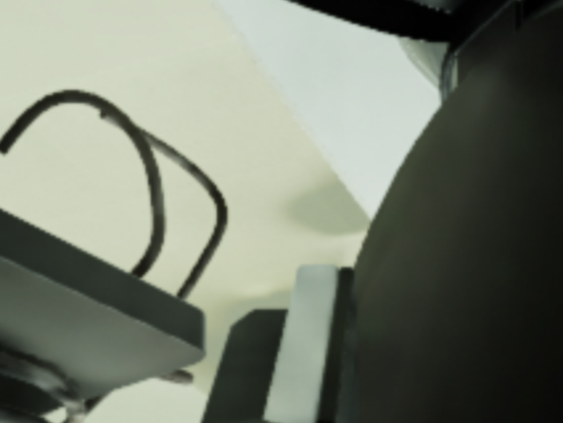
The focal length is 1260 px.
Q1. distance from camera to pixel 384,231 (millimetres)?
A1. Close to 269 mm.

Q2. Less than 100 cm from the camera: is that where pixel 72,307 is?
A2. yes

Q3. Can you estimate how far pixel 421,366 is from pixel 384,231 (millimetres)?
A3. About 45 mm apart.

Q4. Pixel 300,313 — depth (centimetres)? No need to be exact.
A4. 14 cm from the camera.

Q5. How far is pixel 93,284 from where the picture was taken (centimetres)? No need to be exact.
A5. Roughly 49 cm.

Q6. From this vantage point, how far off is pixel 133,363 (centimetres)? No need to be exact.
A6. Somewhere near 55 cm.

